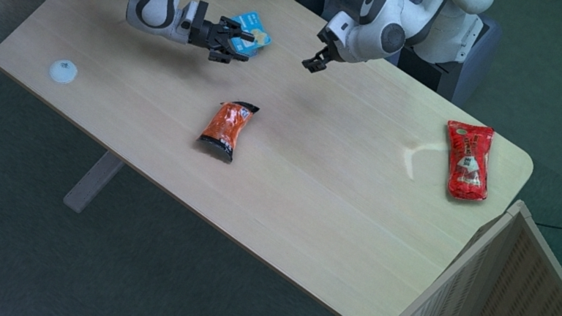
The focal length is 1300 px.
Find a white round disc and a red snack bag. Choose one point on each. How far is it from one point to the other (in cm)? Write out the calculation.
White round disc: pixel (66, 70), depth ≈ 357.5 cm
Red snack bag: pixel (466, 151), depth ≈ 347.9 cm
Offset in the image plane ≈ 110.5 cm
Depth offset = 357.5 - 347.9 = 9.6 cm
Straight-line distance = sqrt(offset in the image plane^2 + depth offset^2) = sqrt(110.5^2 + 9.6^2) = 110.9 cm
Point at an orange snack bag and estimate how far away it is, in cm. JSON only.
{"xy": [219, 141], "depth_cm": 344.4}
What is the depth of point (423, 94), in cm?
360.2
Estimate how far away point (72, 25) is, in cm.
365.0
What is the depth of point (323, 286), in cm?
331.0
